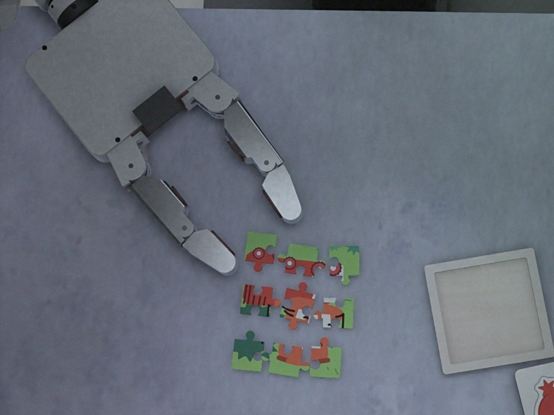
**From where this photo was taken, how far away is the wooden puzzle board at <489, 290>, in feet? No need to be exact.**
4 ft.

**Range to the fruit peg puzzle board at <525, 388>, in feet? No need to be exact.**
4 ft.

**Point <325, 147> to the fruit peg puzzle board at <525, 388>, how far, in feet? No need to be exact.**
1 ft.

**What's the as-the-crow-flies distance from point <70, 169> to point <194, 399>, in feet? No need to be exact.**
1 ft.

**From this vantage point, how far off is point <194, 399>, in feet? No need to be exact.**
4 ft.

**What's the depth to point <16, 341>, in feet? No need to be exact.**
4 ft.

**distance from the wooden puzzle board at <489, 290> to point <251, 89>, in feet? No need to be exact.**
1 ft.

